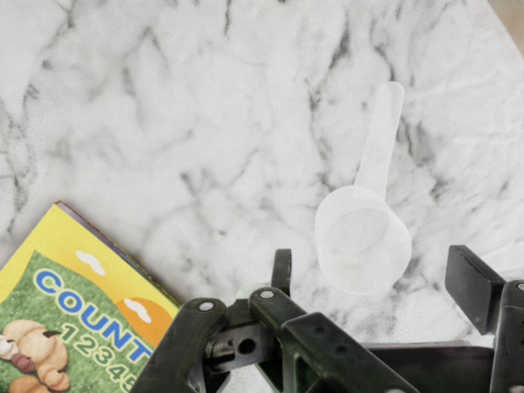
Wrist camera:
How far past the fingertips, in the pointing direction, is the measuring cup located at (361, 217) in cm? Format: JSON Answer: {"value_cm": 5.7}
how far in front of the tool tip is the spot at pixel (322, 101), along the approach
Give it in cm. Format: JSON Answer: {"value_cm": 5.9}
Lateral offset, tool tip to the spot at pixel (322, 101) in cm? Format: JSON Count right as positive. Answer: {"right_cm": -1.7}
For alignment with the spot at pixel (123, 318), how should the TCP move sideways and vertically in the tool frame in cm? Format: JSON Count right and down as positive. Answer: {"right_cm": -14.0, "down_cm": 6.1}
